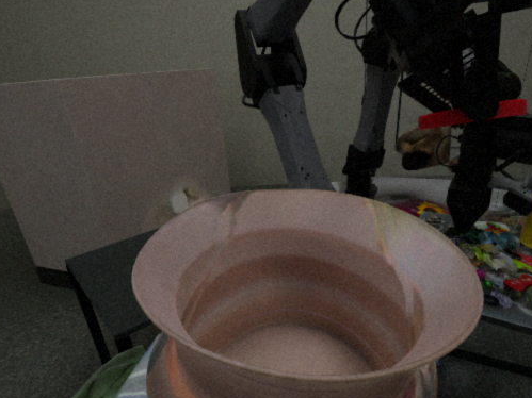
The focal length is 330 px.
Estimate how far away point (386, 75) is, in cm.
71.7
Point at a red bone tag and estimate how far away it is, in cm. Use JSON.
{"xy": [516, 284], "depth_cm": 52.6}
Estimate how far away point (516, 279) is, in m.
0.538
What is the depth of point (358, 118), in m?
2.048
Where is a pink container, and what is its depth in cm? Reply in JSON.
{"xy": [239, 379], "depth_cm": 13.8}
